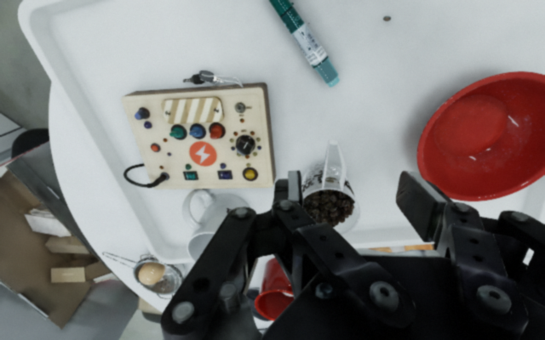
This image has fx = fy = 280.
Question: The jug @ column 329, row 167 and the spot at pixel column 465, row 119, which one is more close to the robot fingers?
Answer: the jug @ column 329, row 167

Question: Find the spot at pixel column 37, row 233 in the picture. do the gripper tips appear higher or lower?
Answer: higher

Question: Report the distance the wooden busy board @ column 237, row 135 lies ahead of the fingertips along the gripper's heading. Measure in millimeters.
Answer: 217 mm

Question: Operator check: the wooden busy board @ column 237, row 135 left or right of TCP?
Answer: left

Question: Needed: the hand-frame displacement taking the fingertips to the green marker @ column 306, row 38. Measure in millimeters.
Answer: left by 14 mm, then up by 80 mm, then forward by 209 mm

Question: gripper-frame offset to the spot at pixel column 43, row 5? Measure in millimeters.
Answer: left by 328 mm, then up by 116 mm, then forward by 222 mm

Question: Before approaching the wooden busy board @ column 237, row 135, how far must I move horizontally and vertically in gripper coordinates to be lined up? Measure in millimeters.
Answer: left by 102 mm, then down by 40 mm

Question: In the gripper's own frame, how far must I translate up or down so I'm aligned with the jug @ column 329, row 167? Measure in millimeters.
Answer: down by 69 mm

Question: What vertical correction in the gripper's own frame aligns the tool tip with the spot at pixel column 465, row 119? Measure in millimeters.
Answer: down by 15 mm

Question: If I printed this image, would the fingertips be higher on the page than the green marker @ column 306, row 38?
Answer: no

